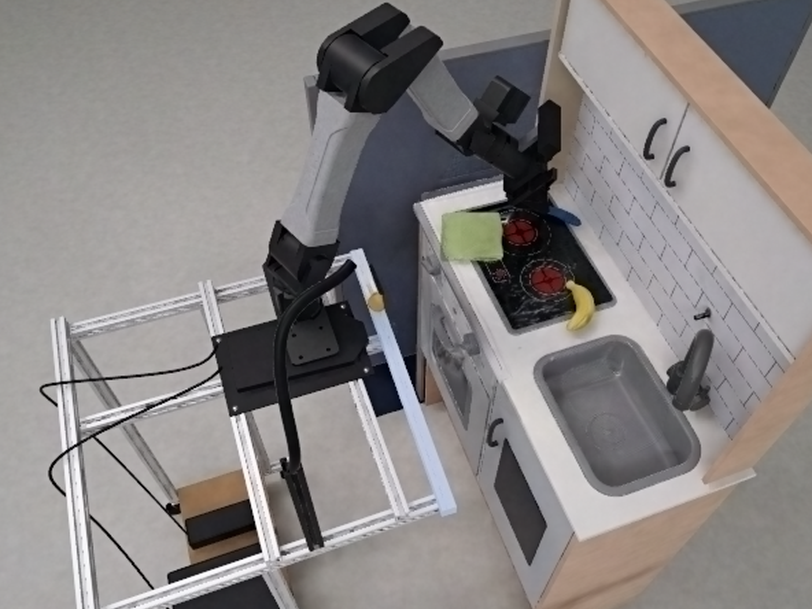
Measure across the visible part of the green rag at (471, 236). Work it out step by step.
Actual size ≈ 10.5 cm
Opposite edges: (440, 235), (501, 237)
Size in pixels = √((501 − 440)² + (237 − 235)²) = 61 px
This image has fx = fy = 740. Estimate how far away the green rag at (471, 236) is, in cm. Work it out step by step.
Depth = focal length × actual size ÷ size in pixels = 740 × 10.5 ÷ 61 = 127.4 cm
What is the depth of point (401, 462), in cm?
176.8
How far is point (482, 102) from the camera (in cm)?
111.4
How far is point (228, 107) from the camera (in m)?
2.50
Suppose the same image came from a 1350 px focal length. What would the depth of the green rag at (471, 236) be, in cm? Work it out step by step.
Depth = focal length × actual size ÷ size in pixels = 1350 × 10.5 ÷ 61 = 232.4 cm
